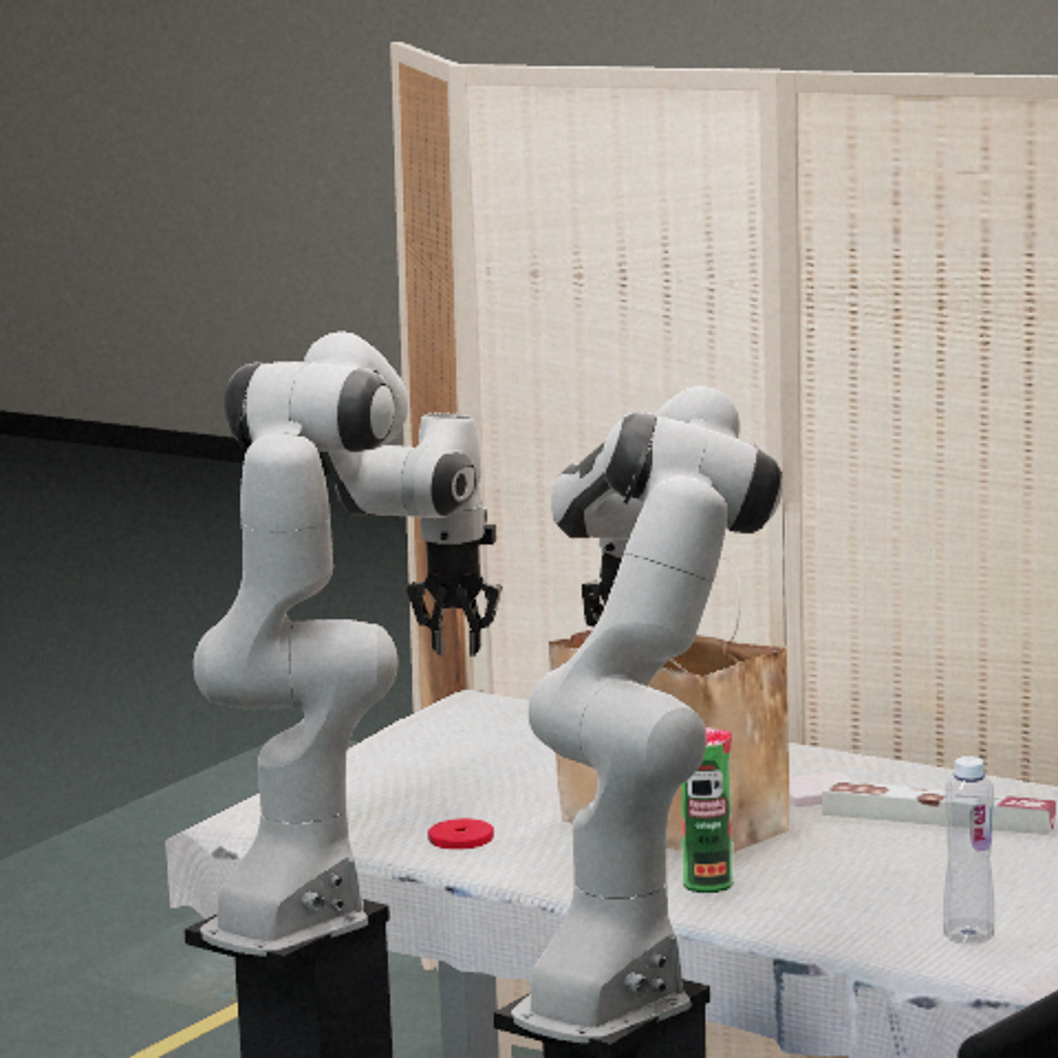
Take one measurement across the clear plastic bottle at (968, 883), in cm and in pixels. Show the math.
Real size: about 21.1 cm
Edge pixels: (968, 778), (968, 942)
Apparent size = 942 - 778 = 164 px
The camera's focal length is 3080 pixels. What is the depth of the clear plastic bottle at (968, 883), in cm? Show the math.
Depth = focal length * real size / apparent size = 3080 * 21.1 / 164 = 396.3 cm
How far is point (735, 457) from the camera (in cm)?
365.2
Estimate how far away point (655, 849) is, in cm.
359.1
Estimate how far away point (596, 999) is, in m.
3.547
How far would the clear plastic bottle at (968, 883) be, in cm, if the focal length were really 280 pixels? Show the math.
Depth = focal length * real size / apparent size = 280 * 21.1 / 164 = 36.0 cm
